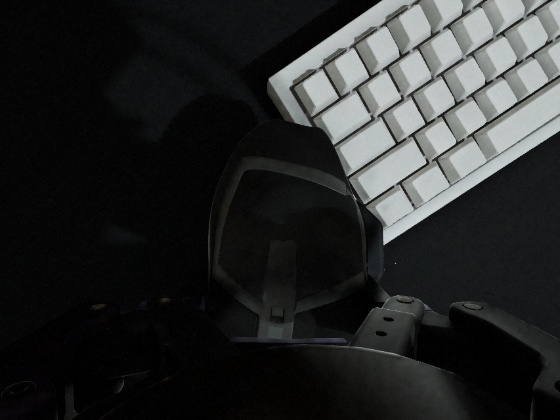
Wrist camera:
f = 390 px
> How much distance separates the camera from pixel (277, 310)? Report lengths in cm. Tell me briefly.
14.8 centimeters, roughly.
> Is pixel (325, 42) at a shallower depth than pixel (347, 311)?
No.
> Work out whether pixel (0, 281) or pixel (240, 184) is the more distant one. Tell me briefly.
Pixel (0, 281) is more distant.
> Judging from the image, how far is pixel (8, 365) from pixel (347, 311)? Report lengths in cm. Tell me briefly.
The distance is about 10.7 centimeters.
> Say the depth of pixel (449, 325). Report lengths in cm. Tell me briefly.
It's roughly 12.0 centimeters from the lens.
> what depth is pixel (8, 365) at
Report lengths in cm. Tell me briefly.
Looks like 8.3 centimeters.
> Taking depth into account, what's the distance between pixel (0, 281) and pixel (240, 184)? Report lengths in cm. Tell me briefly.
18.7 centimeters or so.
